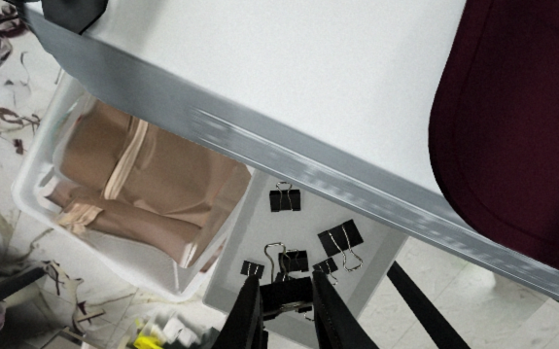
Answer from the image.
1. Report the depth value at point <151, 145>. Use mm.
259 mm
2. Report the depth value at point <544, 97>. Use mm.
89 mm
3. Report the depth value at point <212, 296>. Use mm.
191 mm
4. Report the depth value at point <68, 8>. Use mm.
100 mm
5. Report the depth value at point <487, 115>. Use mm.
86 mm
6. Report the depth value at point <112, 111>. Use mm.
242 mm
